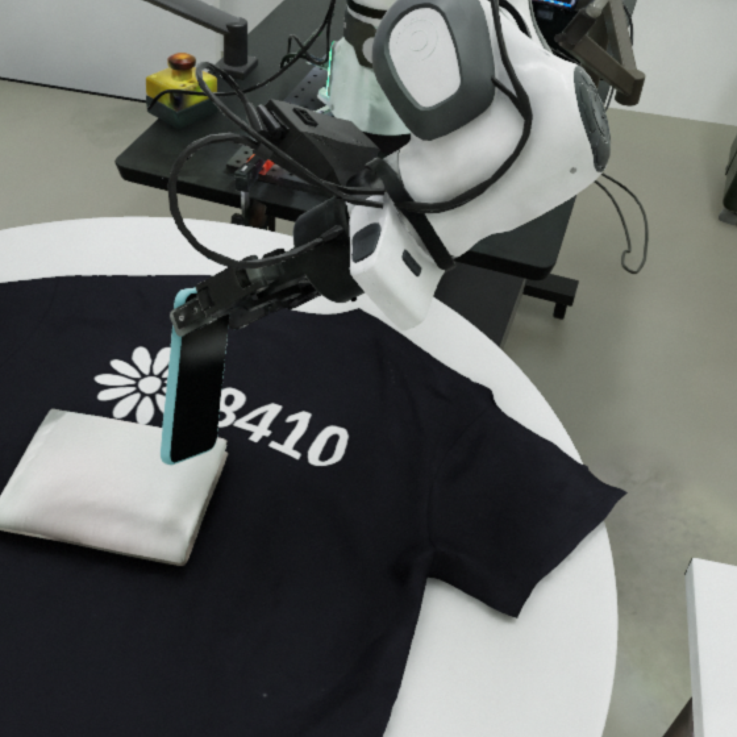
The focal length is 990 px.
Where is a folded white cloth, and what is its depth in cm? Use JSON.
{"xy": [63, 473], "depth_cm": 86.0}
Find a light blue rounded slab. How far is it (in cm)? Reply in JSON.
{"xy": [191, 428], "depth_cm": 80.9}
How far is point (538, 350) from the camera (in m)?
2.20
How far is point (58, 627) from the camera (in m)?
0.78
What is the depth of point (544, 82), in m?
0.64
